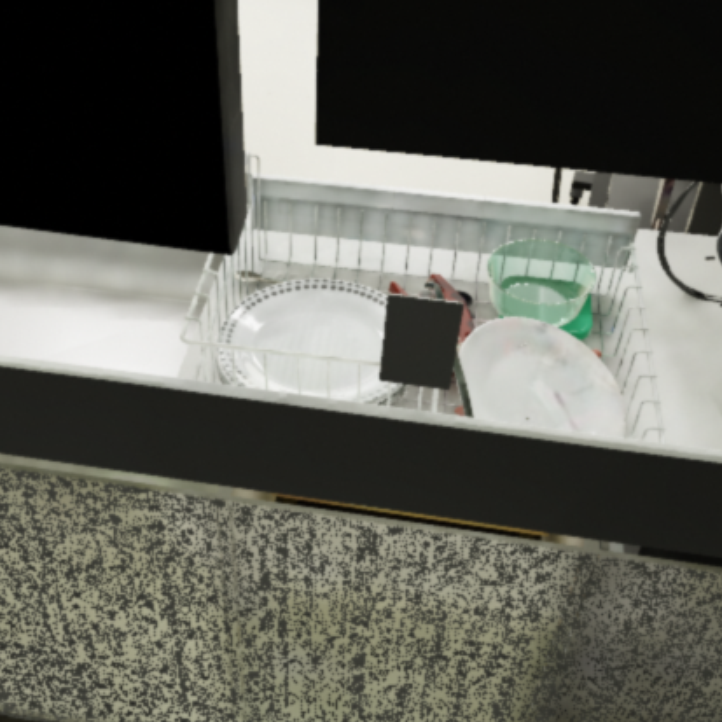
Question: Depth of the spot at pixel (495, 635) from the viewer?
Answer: ~1.36 m.

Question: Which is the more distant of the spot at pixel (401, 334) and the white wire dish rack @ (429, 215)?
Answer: The white wire dish rack @ (429, 215).

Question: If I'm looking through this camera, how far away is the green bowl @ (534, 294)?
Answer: ~1.46 m.

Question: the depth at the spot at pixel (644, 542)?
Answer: ~1.16 m.

